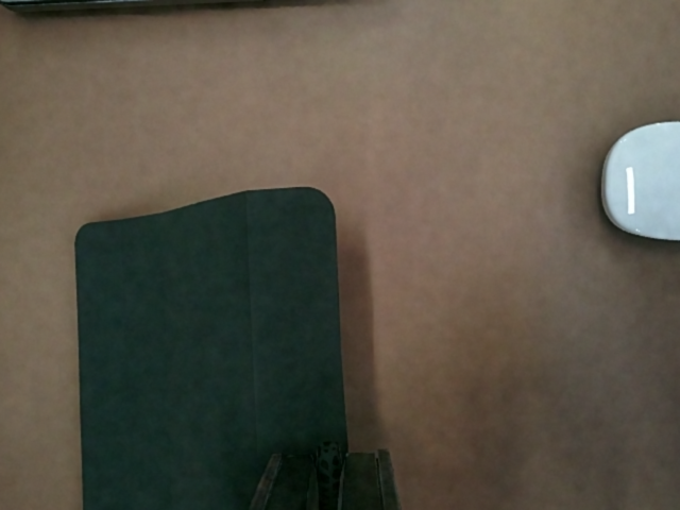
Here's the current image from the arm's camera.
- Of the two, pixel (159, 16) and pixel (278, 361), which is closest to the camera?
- Pixel (278, 361)
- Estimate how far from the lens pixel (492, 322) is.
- 0.232 m
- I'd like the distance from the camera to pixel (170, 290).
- 0.202 m
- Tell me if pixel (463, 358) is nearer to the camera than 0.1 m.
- No
